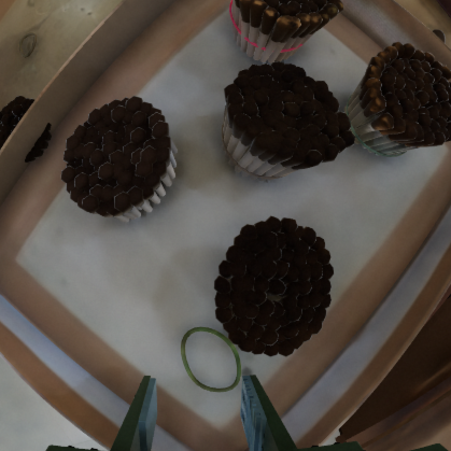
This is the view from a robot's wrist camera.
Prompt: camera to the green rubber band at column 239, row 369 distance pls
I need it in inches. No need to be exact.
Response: about 8 in

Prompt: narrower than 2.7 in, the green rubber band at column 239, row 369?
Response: yes

